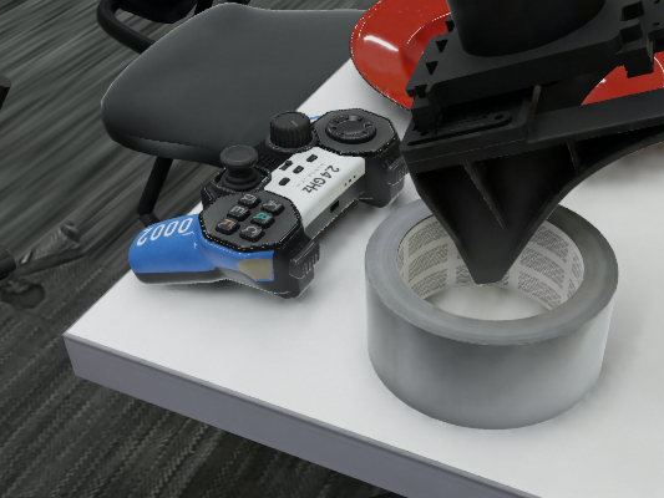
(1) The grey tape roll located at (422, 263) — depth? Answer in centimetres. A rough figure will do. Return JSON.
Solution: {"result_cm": 41}
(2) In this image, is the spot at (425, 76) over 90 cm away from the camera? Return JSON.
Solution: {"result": false}
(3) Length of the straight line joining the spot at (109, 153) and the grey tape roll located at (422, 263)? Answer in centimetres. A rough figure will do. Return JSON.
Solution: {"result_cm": 165}
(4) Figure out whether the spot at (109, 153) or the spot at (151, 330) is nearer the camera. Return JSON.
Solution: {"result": "spot at (151, 330)"}
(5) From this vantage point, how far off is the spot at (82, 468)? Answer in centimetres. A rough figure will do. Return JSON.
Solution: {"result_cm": 128}
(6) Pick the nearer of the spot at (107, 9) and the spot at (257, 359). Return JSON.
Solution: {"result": "spot at (257, 359)"}
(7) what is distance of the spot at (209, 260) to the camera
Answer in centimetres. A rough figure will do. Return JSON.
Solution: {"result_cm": 41}
